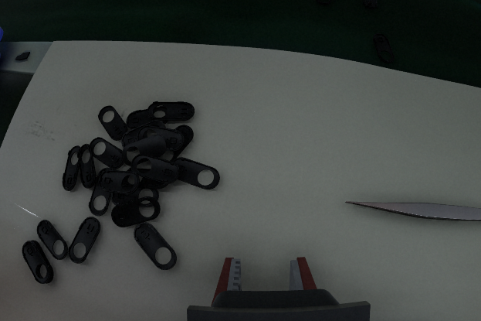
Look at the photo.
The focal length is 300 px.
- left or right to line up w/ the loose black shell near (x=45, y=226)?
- I'd say left.
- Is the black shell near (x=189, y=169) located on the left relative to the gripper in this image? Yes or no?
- Yes.
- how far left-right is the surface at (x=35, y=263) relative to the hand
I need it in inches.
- Roughly 6 inches to the left for the surface at (x=35, y=263).
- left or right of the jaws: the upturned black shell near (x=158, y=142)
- My answer: left.
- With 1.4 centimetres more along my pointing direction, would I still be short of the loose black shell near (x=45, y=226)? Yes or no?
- Yes.
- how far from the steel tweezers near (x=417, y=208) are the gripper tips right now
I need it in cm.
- Close to 10 centimetres.
